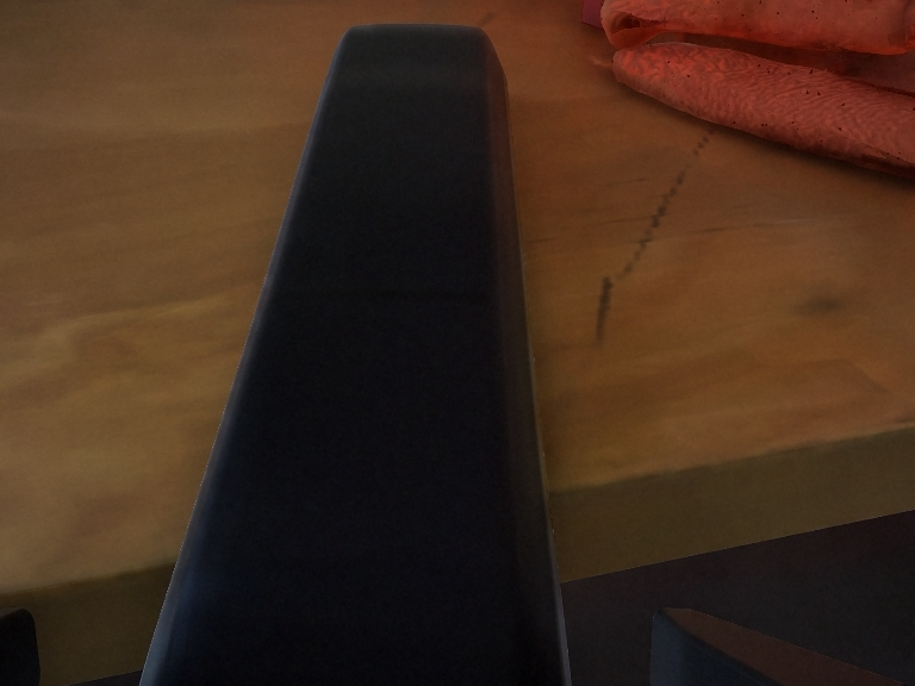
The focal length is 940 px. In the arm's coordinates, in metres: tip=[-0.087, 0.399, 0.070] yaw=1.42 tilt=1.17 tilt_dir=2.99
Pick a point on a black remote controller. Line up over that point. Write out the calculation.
Black remote controller: at (337, 469)
Spot straight below the gripper: (349, 683)
Offset right in the image ~ -0.001 m
Offset up in the image ~ 0.014 m
Image right, in the arm's axes = (cos(yaw), sin(yaw)) = (cos(1.42), sin(1.42)) = (0.150, 0.989)
Image up, in the arm's axes = (-sin(yaw), cos(yaw)) = (-0.989, 0.150)
Move = offset right * image right + offset up * image up = -0.001 * (0.150, 0.989) + 0.014 * (-0.989, 0.150) = (-0.014, 0.001) m
Target = tip + move = (-0.087, 0.399) + (-0.014, 0.001) = (-0.101, 0.400) m
Distance to move = sqrt((-0.014)**2 + 0.001**2) = 0.014 m
Lined up already (within 0.02 m)? 0.014 < 0.02, so yes
